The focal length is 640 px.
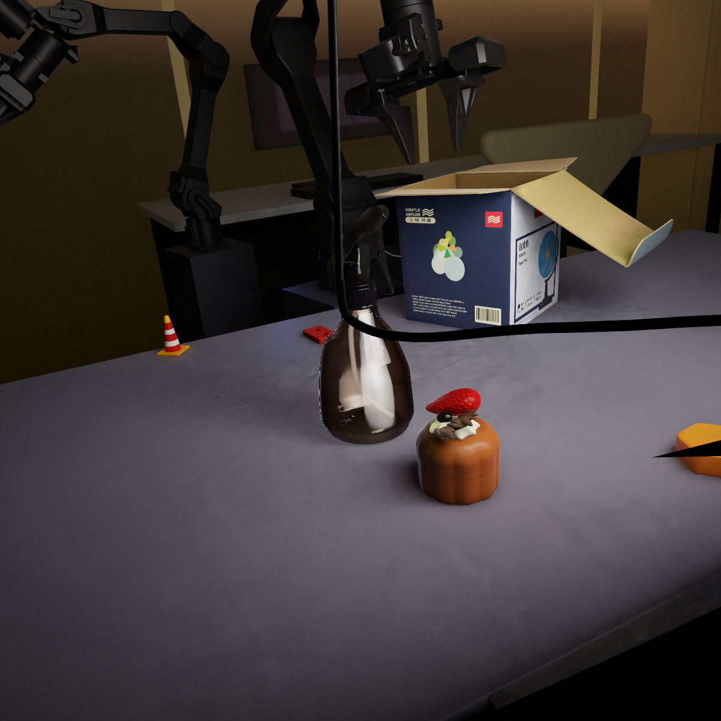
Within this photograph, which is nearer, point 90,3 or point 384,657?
point 384,657

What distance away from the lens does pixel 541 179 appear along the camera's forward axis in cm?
69.0

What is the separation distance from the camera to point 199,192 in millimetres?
1259

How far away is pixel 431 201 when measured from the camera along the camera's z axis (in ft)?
2.311

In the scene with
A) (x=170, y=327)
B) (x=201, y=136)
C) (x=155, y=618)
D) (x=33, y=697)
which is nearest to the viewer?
(x=33, y=697)

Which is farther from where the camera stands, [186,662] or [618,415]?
[618,415]

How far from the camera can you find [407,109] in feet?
2.514

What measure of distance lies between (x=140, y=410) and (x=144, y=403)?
1.4 cm

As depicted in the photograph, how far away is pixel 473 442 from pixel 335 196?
236 millimetres

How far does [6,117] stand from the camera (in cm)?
102.5

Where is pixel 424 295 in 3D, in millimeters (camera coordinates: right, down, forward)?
(76, -77, 754)

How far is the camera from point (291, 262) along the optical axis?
95.74 inches

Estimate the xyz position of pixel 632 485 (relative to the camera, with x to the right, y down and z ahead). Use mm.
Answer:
(183, 84, 428)

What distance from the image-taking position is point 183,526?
42.9cm

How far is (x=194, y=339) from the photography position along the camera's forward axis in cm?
136.6

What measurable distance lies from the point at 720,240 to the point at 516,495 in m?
0.806

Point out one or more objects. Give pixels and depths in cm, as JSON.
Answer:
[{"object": "brown chocolate cake", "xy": [462, 445], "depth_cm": 41.1}, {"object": "spray bottle", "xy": [349, 392], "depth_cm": 48.8}, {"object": "cardboard box", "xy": [513, 237], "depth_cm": 66.7}]

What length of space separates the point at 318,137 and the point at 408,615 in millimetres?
707
